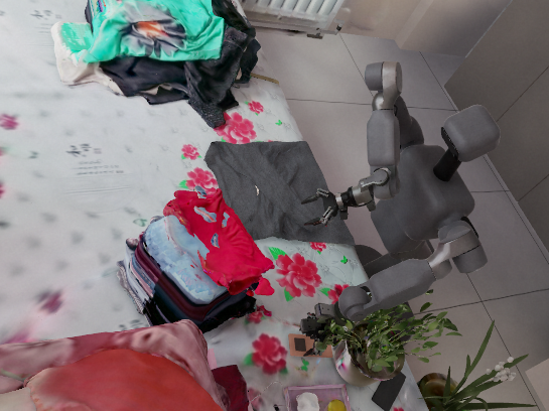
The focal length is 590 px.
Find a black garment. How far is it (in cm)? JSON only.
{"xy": [208, 94], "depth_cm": 244.4}
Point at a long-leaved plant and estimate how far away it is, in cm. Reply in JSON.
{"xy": [441, 402], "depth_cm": 234.7}
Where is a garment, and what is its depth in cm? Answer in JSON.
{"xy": [78, 60], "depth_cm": 220.6}
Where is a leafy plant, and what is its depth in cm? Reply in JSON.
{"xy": [375, 353], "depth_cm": 165.8}
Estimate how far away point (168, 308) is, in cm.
168.0
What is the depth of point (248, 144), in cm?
240.6
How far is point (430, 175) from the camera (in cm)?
206.2
